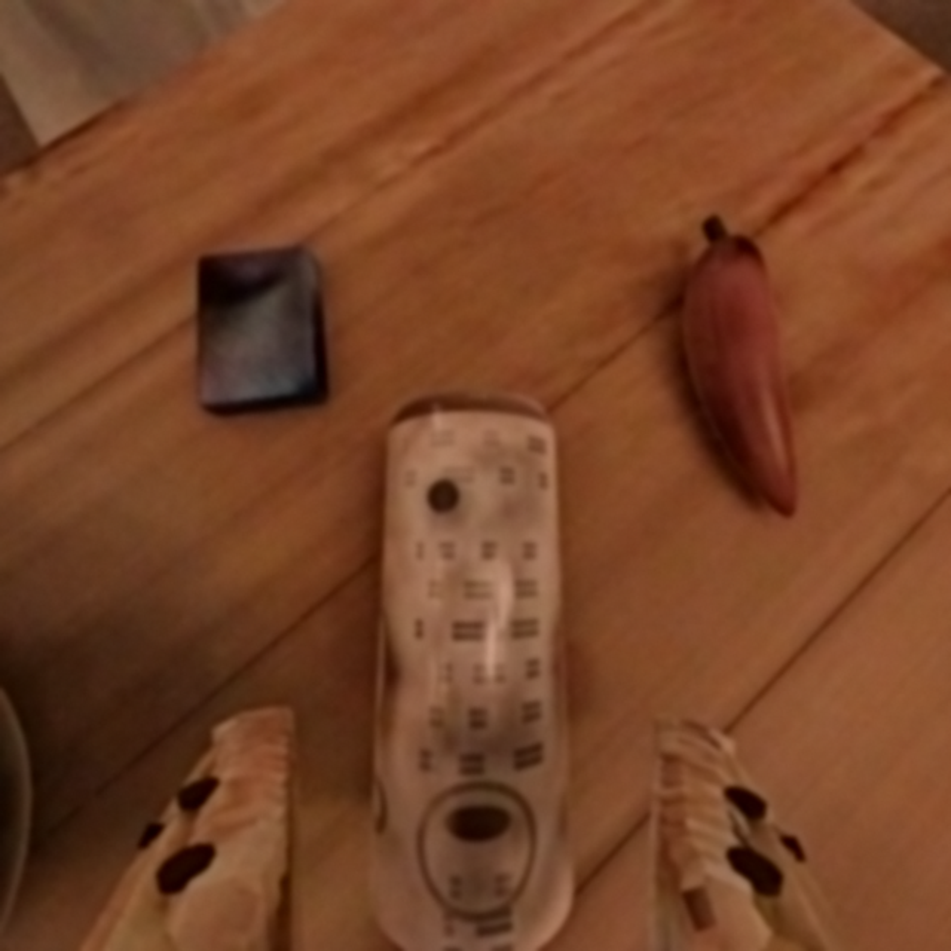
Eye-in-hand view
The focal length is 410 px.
In a straight line, how far is the spot at pixel (338, 338) from the fingertips? I need it in inches. Digits only. Answer: 7.2
In the wrist camera image, what side-to-side and up-down translation aligns the tool tip with the spot at pixel (875, 500)? I need it in inches. Digits only. Use signs: + is right and up. Answer: [+7.5, +2.7]
Forward distance along the approach axis, fingertips to the spot at pixel (596, 607)? I need it in inches. Digits only. Answer: 1.8
Teleop check — nudging the hand 0.95 inches forward, would it still be short of the spot at pixel (875, 500)? Answer: yes
up or down in the cam view to aim at the spot at pixel (596, 607) Answer: up
What side-to-side motion aligns the claw with the spot at pixel (596, 607)? I need it in inches. Digits only. Positive means right. Answer: +2.1
